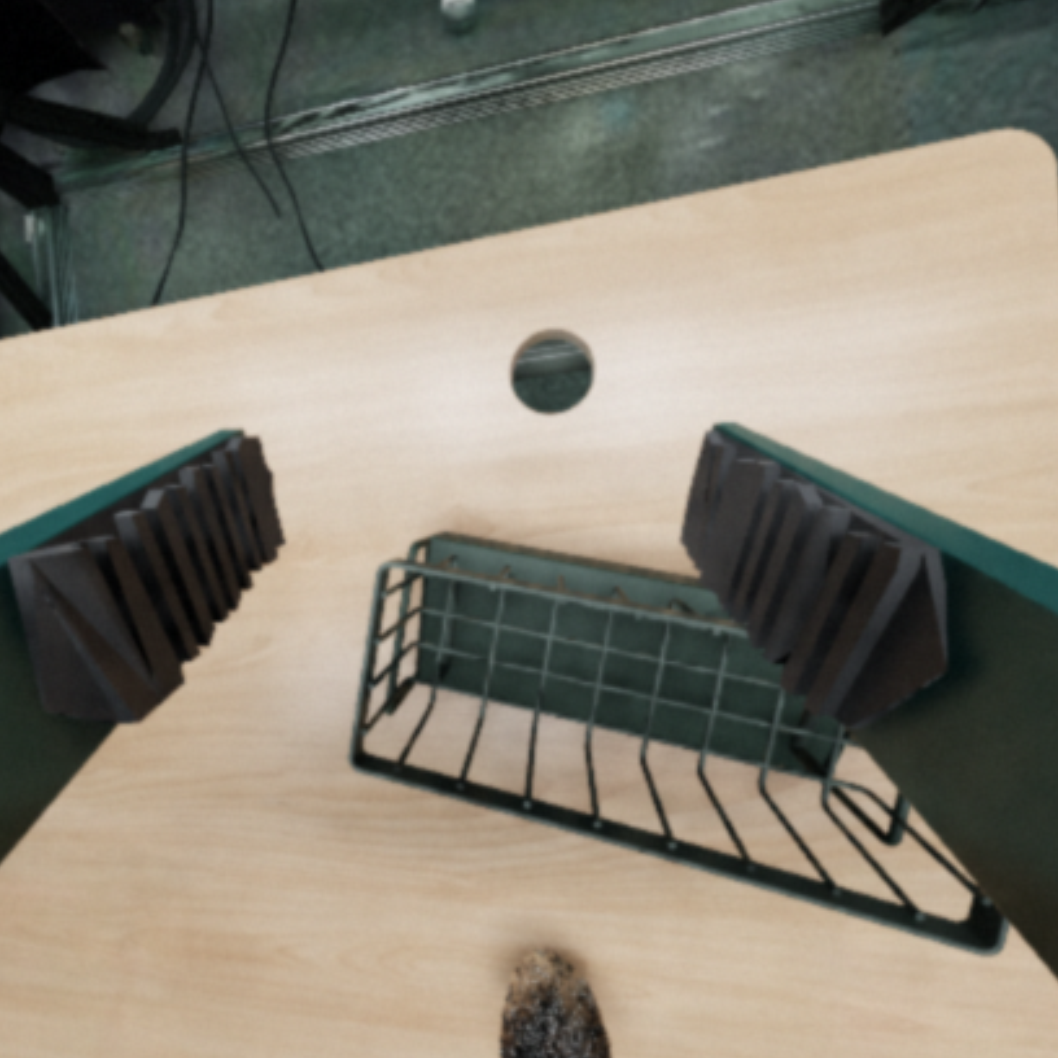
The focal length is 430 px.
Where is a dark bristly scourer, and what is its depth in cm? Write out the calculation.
Location: (553, 1041)
Edges: (501, 1038), (603, 1030)
Apparent size = √((603 - 501)² + (1038 - 1030)²) = 102 px
Actual size ≈ 5.6 cm
Depth = focal length × actual size / apparent size = 430 × 5.6 / 102 = 23.6 cm
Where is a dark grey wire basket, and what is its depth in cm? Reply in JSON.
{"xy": [976, 929], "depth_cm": 14.4}
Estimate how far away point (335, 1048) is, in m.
0.299
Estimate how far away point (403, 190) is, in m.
0.912
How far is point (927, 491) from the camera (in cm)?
22.5
